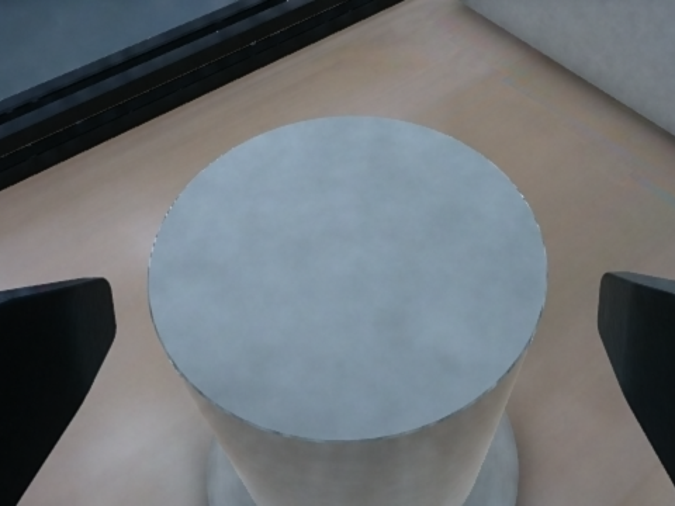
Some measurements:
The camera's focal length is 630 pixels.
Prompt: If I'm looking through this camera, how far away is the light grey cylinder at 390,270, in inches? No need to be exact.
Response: around 4 in

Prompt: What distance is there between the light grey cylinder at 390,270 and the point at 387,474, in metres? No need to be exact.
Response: around 0.03 m

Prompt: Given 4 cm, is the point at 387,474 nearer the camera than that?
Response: no

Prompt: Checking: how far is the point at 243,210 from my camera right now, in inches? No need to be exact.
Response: around 4 in

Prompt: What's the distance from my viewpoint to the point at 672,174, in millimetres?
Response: around 217 mm

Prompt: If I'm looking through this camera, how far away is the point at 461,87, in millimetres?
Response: around 250 mm

